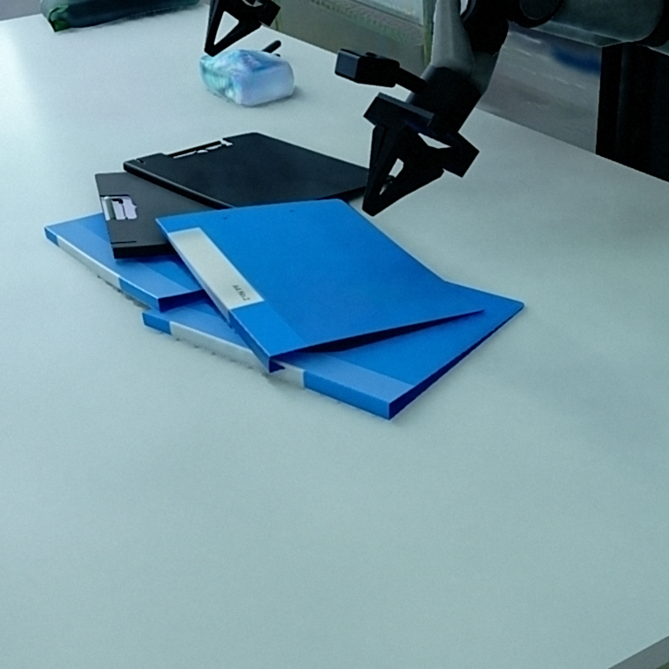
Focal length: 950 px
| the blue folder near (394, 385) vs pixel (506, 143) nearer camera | blue folder near (394, 385) |
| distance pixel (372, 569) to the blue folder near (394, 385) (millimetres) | 206 |
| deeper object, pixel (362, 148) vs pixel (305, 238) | pixel (362, 148) |
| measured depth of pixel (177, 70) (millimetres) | 1866 |
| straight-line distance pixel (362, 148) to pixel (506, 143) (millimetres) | 207 |
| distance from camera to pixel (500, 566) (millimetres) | 646 |
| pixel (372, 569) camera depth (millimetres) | 653 |
